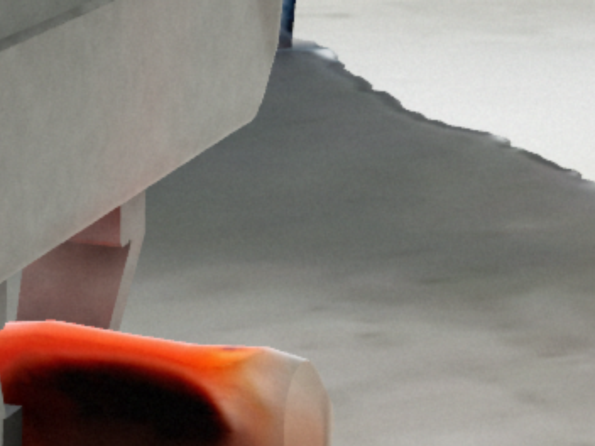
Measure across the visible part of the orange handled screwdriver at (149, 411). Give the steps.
True span ≈ 5.3 cm
Endpoints: (22, 415), (332, 406)
Span in pixels = sqrt((332 - 22)^2 + (415 - 406)^2) = 310 px
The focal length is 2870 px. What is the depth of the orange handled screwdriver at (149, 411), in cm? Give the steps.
Distance = focal length * true span / span in pixels = 2870 * 5.3 / 310 = 49.1 cm
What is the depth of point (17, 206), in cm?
45.4
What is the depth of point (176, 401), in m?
0.49
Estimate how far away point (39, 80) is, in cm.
45.8
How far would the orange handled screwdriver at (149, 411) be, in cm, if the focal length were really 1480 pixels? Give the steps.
Distance = focal length * true span / span in pixels = 1480 * 5.3 / 310 = 25.3 cm
